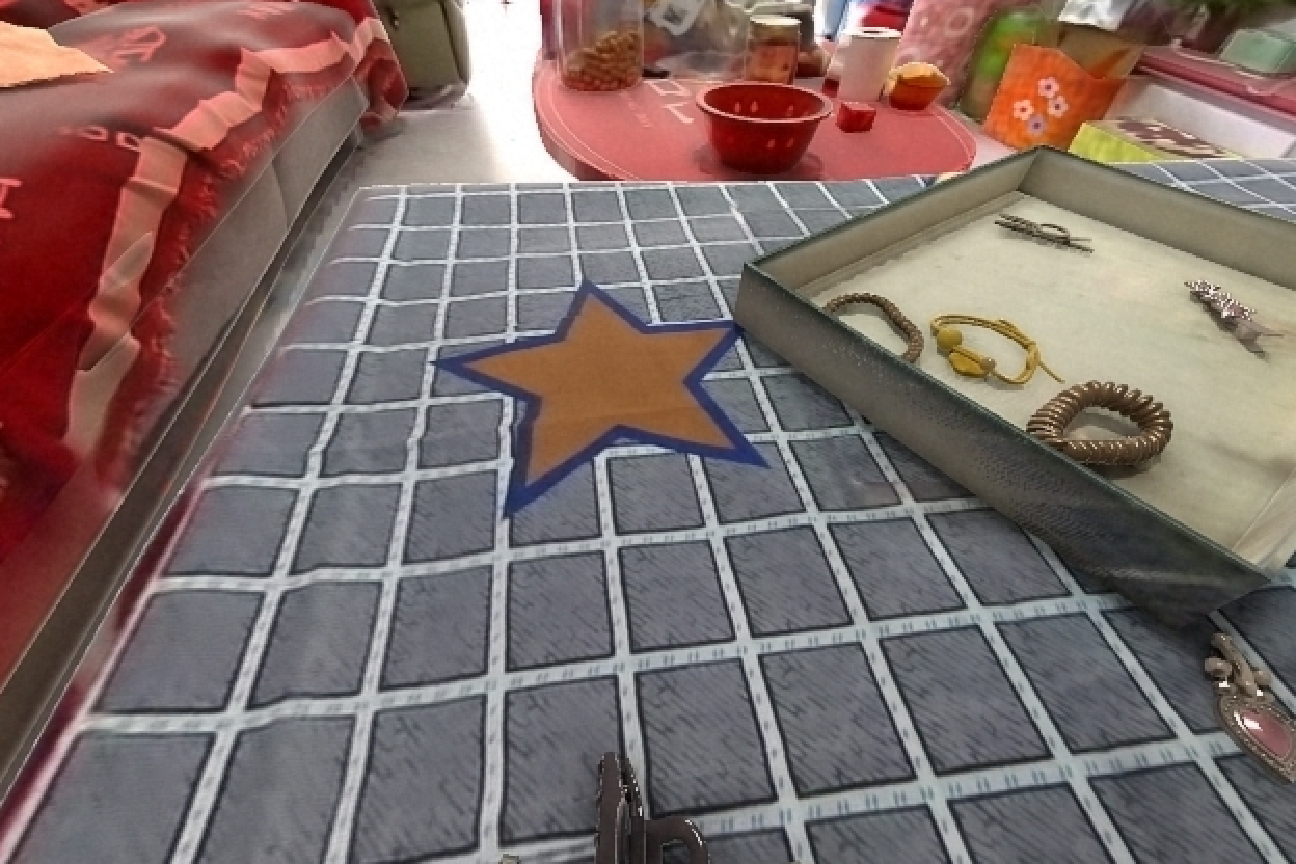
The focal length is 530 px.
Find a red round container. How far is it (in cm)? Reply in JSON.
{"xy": [779, 125], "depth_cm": 63.8}
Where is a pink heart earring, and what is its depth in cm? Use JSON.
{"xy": [1251, 707], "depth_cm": 15.4}
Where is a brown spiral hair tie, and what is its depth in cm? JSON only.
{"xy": [1147, 418], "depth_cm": 21.9}
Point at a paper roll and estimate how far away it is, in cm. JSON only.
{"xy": [862, 48], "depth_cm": 87.8}
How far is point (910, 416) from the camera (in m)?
0.218
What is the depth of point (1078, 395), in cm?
22.4
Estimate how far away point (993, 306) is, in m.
0.290
